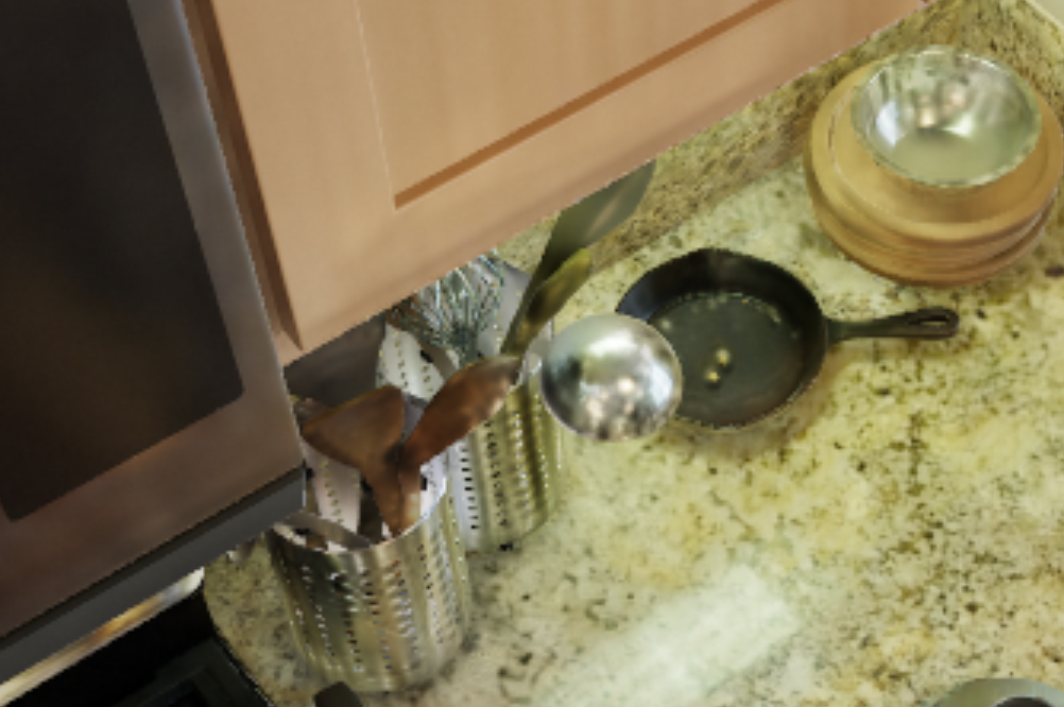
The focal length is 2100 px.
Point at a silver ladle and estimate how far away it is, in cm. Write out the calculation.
Pixel: (625, 390)
Edge pixels: (560, 329), (659, 428)
Size in pixels = √((659 − 560)² + (428 − 329)²) = 140 px
True size ≈ 8.5 cm
Distance = focal length × true size ÷ size in pixels = 2100 × 8.5 ÷ 140 = 127.5 cm
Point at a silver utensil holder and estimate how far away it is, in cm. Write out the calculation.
Pixel: (444, 616)
Edge pixels: (287, 612), (464, 556)
Size in pixels = √((464 − 287)² + (612 − 556)²) = 186 px
True size ≈ 11.5 cm
Distance = focal length × true size ÷ size in pixels = 2100 × 11.5 ÷ 186 = 129.8 cm
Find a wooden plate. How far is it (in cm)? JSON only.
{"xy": [950, 259], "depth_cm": 154.6}
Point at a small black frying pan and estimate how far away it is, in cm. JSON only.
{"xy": [769, 313], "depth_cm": 157.1}
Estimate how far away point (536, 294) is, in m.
1.308
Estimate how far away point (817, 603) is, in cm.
143.1
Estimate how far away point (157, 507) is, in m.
0.799
